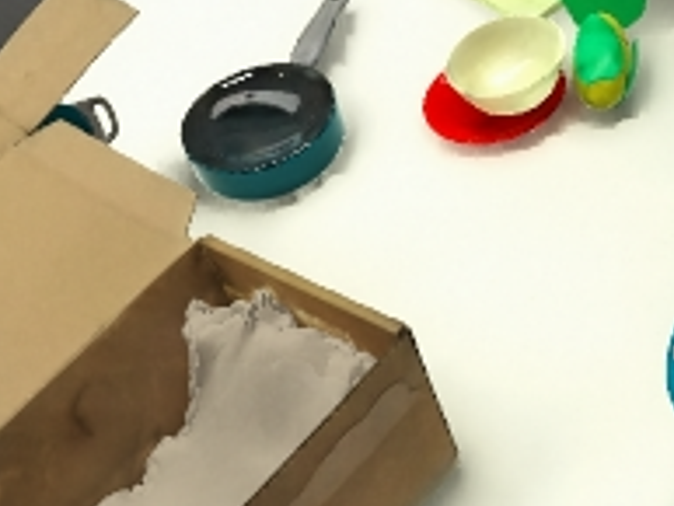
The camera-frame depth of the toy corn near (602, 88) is 93.6 cm.
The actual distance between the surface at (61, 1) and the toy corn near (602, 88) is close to 35.5 cm.
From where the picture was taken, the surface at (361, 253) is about 93.4 cm away.
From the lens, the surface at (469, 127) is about 98.3 cm away.
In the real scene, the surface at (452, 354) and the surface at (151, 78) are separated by 39.8 cm, point to point.
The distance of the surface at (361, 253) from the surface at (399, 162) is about 8.4 cm.
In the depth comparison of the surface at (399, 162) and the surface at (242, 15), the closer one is the surface at (399, 162).
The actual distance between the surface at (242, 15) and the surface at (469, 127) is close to 25.8 cm.
